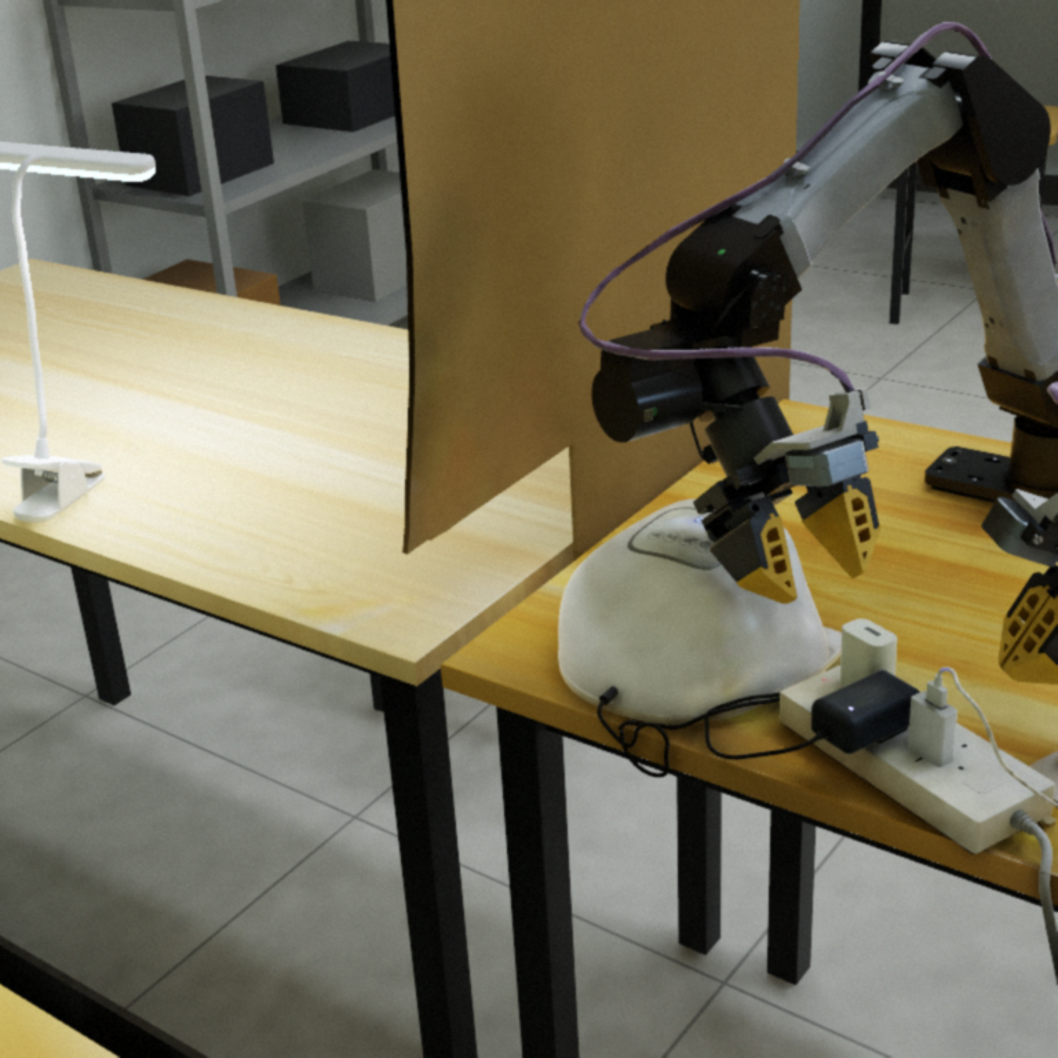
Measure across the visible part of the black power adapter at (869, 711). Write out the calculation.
True size ≈ 7.6 cm
Endpoints: (819, 734), (917, 689)
Size in the image = √((917 − 819)² + (734 − 689)²) = 108 px
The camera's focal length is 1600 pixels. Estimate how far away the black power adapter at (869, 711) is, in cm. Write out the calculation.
Distance from the camera = focal length × true size / size in the image = 1600 × 7.6 / 108 = 112.6 cm
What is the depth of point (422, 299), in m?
1.143
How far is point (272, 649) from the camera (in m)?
2.770
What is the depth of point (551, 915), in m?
1.417
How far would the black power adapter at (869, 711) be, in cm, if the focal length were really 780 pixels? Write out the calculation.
Distance from the camera = focal length × true size / size in the image = 780 × 7.6 / 108 = 54.9 cm
